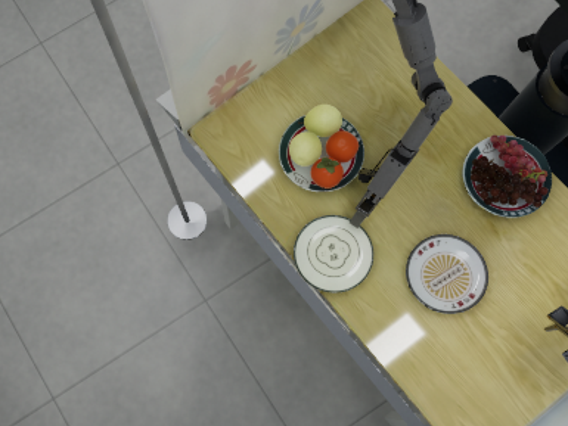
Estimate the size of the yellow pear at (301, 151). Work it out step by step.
Physical size ~ 7.4 cm
Edges: (293, 160), (317, 137)
Size in pixels = sqrt((317 - 293)**2 + (160 - 137)**2) = 33 px
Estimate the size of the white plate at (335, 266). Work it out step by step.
Physical size ~ 17.7 cm
Edges: (293, 254), (373, 254)
Size in pixels = 373 - 293 = 80 px
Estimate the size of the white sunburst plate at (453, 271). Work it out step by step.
Physical size ~ 17.9 cm
Edges: (406, 274), (488, 274)
Size in pixels = 488 - 406 = 82 px
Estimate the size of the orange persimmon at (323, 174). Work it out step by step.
Physical size ~ 6.9 cm
Edges: (315, 183), (337, 161)
Size in pixels = sqrt((337 - 315)**2 + (183 - 161)**2) = 31 px
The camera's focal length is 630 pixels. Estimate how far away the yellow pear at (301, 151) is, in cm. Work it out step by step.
Depth = focal length * physical size / size in pixels = 630 * 7.4 / 33 = 141.3 cm
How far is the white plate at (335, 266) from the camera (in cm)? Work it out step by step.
Depth = focal length * physical size / size in pixels = 630 * 17.7 / 80 = 139.4 cm
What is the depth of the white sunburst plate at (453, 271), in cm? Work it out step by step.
Depth = focal length * physical size / size in pixels = 630 * 17.9 / 82 = 137.5 cm
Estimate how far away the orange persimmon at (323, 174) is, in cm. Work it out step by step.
Depth = focal length * physical size / size in pixels = 630 * 6.9 / 31 = 140.2 cm
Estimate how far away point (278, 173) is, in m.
1.476
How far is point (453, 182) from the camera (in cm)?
145.1
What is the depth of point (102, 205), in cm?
225.5
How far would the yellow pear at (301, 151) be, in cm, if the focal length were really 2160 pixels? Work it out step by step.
Depth = focal length * physical size / size in pixels = 2160 * 7.4 / 33 = 484.4 cm
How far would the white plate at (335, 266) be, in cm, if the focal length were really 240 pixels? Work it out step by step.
Depth = focal length * physical size / size in pixels = 240 * 17.7 / 80 = 53.1 cm
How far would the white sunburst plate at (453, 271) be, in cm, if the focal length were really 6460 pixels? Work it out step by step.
Depth = focal length * physical size / size in pixels = 6460 * 17.9 / 82 = 1410.2 cm
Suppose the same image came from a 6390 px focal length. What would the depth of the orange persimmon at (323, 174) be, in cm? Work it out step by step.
Depth = focal length * physical size / size in pixels = 6390 * 6.9 / 31 = 1422.3 cm
